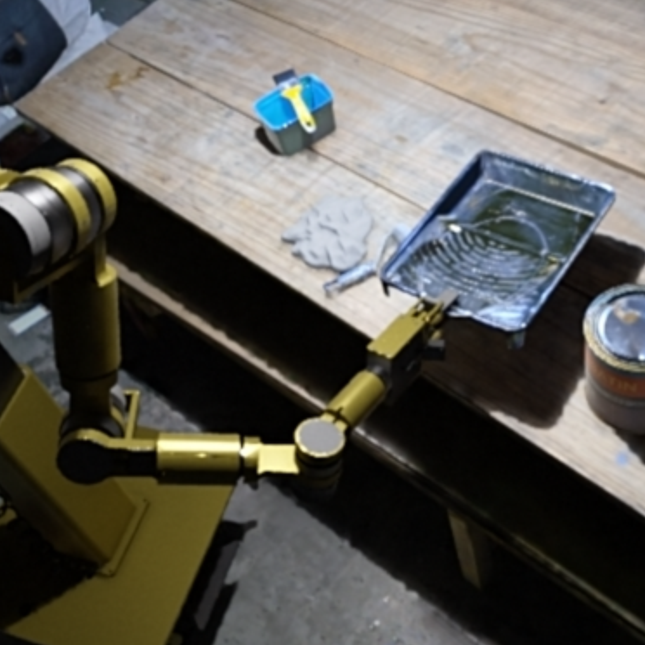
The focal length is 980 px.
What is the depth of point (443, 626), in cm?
204.8
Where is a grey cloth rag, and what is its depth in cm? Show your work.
Location: (338, 238)
Edge pixels: (302, 260), (367, 211)
Apparent size = √((367 − 302)² + (260 − 211)²) = 81 px
Real size ≈ 15.8 cm
Distance = focal length × real size ÷ apparent size = 980 × 15.8 ÷ 81 = 191.2 cm
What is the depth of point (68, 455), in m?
1.240
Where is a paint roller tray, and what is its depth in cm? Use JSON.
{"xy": [507, 243], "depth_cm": 156.9}
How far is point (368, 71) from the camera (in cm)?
211.4
